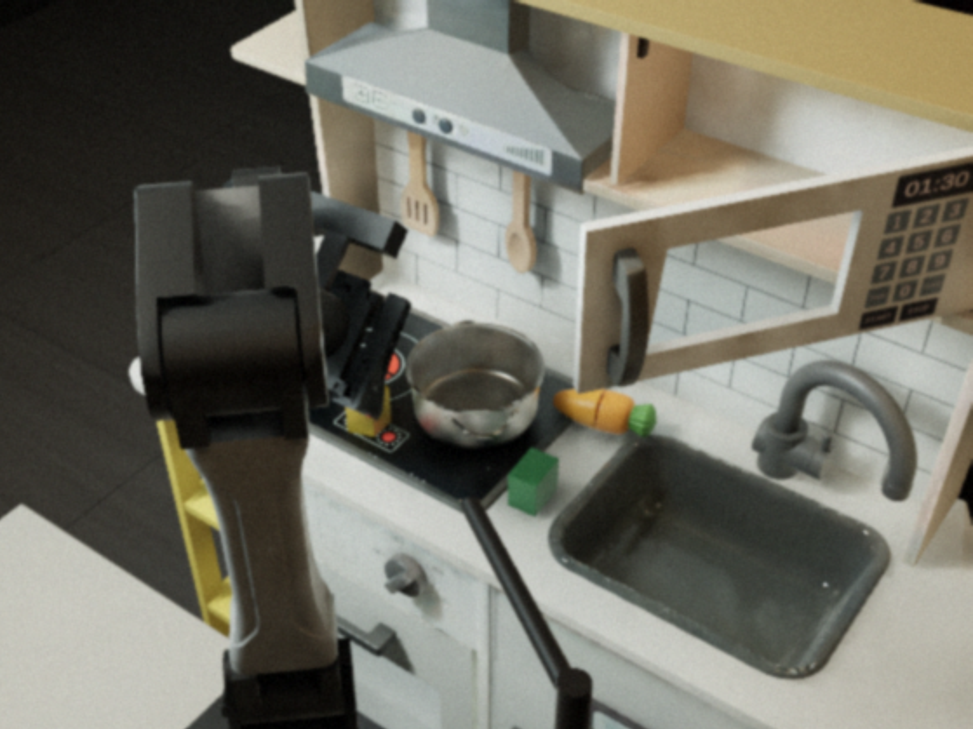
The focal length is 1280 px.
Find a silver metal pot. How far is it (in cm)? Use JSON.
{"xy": [493, 404], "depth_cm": 116.9}
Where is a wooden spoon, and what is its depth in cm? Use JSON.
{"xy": [517, 256], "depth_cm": 117.2}
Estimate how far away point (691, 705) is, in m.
0.97
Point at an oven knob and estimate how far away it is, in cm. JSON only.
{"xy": [413, 585], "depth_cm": 110.4}
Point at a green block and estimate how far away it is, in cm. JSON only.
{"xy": [523, 482], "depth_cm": 105.2}
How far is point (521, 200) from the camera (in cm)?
112.2
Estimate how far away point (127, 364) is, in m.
2.11
